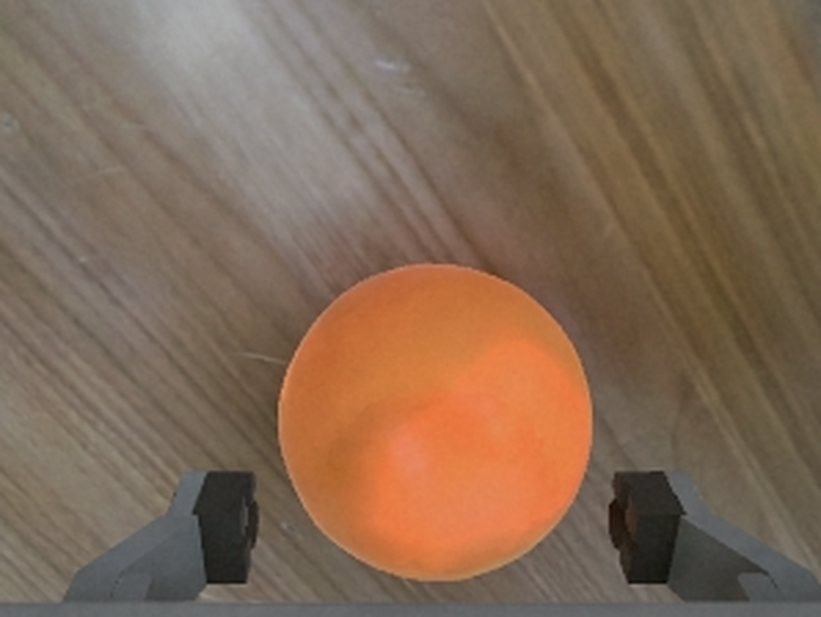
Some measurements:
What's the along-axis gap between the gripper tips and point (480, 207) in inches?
approx. 2.6 inches

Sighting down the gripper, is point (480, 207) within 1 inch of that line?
no

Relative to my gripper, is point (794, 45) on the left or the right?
right

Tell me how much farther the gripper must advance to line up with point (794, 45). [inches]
approx. 2.5 inches

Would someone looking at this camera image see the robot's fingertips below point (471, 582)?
no

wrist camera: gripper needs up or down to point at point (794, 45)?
up

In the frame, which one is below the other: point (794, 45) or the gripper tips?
the gripper tips

